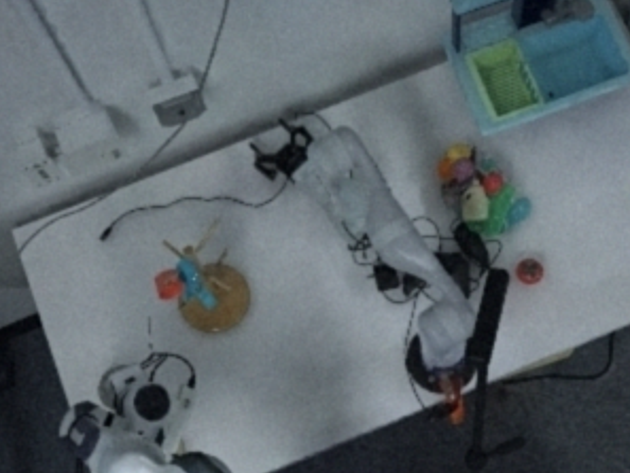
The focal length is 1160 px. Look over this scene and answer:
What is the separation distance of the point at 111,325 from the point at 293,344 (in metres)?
0.420

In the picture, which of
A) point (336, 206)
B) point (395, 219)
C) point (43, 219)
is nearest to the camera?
point (395, 219)

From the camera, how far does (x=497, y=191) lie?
8.511ft

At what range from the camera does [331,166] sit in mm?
2335

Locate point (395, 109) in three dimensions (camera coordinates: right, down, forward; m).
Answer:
(0.194, -0.306, 2.780)

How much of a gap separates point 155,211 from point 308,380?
54.8 centimetres

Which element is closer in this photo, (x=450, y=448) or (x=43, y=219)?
(x=43, y=219)

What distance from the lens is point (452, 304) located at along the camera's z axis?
2252 millimetres

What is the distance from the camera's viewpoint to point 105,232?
2.721m

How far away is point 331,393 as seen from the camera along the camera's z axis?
2.565 metres

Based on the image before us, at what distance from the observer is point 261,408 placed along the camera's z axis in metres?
2.566

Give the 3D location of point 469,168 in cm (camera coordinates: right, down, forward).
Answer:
(35.2, -15.4, 262.6)

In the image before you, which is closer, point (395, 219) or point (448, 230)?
point (395, 219)

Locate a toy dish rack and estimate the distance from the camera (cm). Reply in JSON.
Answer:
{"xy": [499, 54], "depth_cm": 271.4}

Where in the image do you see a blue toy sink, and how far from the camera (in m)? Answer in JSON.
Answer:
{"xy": [590, 64], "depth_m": 2.771}

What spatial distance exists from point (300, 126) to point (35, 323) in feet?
3.771

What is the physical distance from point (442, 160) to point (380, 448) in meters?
0.964

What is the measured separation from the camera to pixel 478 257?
2611 mm

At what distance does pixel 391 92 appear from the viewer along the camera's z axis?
9.172 ft
